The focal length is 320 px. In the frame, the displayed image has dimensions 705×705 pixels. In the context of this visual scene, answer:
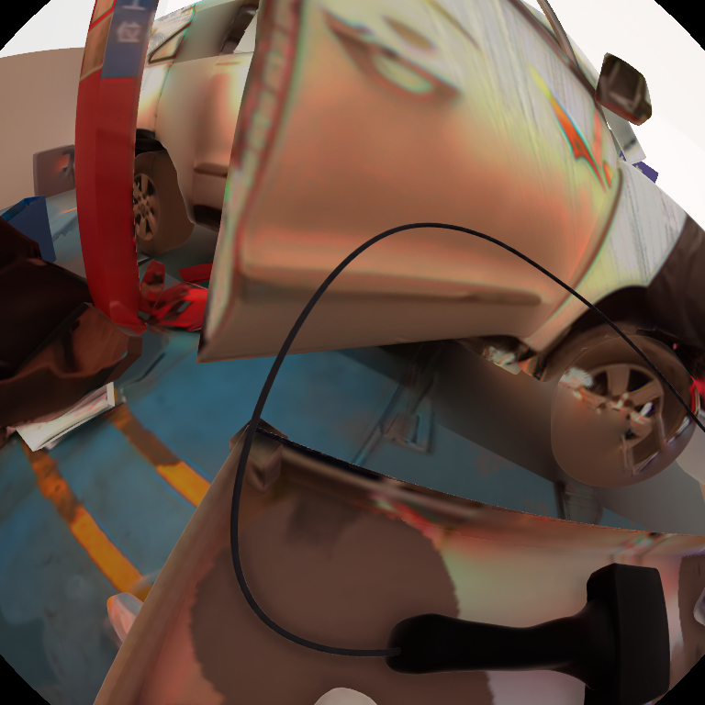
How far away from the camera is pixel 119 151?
0.733m

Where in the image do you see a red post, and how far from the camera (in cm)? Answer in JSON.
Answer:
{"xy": [117, 116], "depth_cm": 64.3}

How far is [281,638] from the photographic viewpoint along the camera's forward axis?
119 millimetres

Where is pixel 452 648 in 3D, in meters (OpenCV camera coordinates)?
(0.047, 0.141, 0.101)

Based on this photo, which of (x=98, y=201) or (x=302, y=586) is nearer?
(x=302, y=586)

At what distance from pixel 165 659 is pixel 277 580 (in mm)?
84

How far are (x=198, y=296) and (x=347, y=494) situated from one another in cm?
141.9

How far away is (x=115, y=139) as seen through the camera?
68.9cm

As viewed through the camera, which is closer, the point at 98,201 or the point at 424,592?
the point at 424,592

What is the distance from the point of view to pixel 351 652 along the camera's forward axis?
111mm

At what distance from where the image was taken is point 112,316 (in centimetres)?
105.6

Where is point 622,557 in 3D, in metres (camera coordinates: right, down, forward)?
(0.252, 0.191, 0.176)

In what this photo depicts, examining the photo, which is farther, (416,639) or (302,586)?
(302,586)

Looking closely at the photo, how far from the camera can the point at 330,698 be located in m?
0.077

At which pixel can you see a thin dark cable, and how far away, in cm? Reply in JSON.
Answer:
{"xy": [306, 310], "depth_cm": 18.7}

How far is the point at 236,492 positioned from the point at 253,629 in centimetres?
8.1

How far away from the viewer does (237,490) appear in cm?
14.6

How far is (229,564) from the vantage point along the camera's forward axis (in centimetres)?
14.6

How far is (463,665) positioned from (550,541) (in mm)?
125
